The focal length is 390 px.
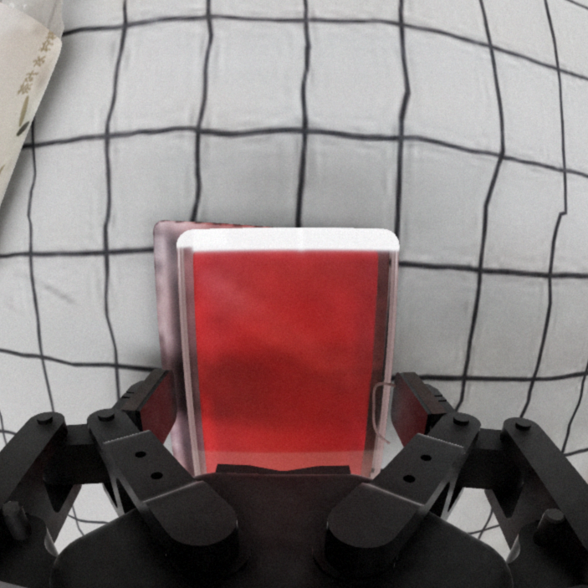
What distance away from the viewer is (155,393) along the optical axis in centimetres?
12.0

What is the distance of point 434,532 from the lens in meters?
0.059

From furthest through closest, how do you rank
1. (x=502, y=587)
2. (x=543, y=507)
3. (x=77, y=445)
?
(x=77, y=445) → (x=543, y=507) → (x=502, y=587)

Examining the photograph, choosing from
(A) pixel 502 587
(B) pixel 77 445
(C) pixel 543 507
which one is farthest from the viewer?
(B) pixel 77 445

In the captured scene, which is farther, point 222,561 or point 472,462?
point 472,462

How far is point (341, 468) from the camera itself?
0.083 m

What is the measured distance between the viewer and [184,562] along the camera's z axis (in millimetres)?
49

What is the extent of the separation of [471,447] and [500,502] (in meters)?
0.022

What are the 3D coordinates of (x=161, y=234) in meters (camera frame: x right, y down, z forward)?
(-0.048, -0.022, 0.135)

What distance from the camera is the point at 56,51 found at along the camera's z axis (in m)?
0.108

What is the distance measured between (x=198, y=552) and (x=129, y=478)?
2.5 cm

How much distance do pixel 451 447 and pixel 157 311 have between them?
11.1 cm

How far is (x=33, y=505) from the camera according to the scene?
6.7cm

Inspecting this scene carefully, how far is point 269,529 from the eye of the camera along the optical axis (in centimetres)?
6.2

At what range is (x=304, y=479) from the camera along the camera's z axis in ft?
0.254

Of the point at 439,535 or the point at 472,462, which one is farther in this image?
the point at 472,462

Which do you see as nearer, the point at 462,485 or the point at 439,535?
the point at 439,535

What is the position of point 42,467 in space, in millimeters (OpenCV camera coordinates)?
(-62, 42, 75)

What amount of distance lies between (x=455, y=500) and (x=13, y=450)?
0.390 feet

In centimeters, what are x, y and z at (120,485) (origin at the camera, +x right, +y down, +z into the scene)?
(-4.0, 4.4, 7.6)

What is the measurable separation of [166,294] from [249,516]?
9.4cm

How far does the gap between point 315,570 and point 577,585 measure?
2.05 inches

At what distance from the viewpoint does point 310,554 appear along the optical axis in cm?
5.6
